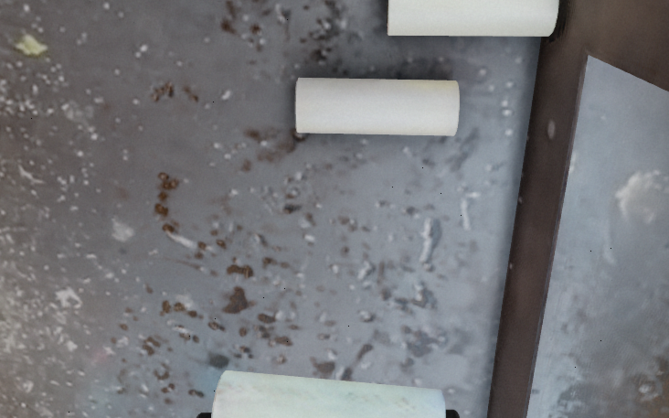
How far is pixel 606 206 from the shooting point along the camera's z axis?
1.015 ft

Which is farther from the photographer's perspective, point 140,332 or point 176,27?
point 140,332

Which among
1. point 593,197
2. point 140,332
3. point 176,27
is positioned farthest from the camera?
point 140,332

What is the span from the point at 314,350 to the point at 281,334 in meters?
0.018

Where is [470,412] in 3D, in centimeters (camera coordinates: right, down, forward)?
(6.9, 10.3, 35.8)

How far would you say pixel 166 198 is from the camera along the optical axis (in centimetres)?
31.7

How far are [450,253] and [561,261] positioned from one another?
0.051m

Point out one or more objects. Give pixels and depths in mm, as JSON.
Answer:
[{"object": "short pale tube", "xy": [357, 98], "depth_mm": 273}]

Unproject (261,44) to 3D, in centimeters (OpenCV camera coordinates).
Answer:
(-3.0, -6.7, 28.8)

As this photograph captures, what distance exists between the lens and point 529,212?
297 mm

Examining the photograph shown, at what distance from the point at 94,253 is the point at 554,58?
0.723ft

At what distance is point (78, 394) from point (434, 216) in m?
0.204

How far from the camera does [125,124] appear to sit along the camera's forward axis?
30.4 centimetres

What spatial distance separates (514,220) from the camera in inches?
12.37

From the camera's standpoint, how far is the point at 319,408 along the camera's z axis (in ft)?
0.573

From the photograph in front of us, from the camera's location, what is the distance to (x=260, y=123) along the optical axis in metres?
0.301

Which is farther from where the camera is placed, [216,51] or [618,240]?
[618,240]

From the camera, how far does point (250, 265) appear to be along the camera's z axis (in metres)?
0.329
